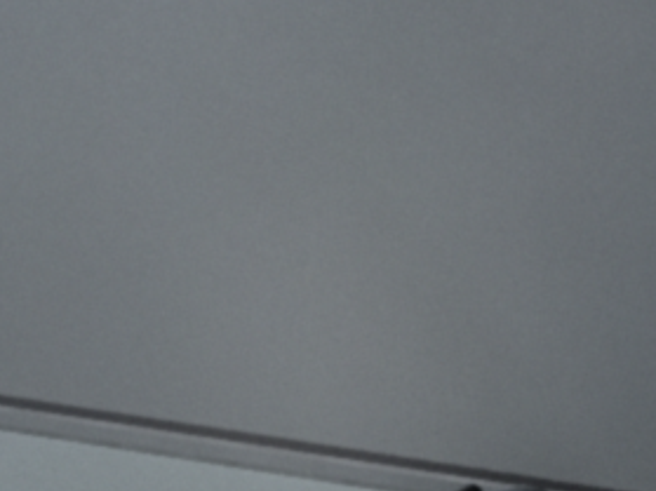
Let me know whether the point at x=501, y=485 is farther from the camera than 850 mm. No
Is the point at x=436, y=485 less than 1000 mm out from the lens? Yes
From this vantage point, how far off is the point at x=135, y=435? Looking through the camera, the point at x=135, y=435 is about 684 mm away.
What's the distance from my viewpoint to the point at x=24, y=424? The point at x=24, y=424 is at a depth of 695 mm.
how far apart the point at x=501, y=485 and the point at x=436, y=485 The real-world distance between the point at x=501, y=485 and the point at x=436, y=485 is approximately 9 mm.
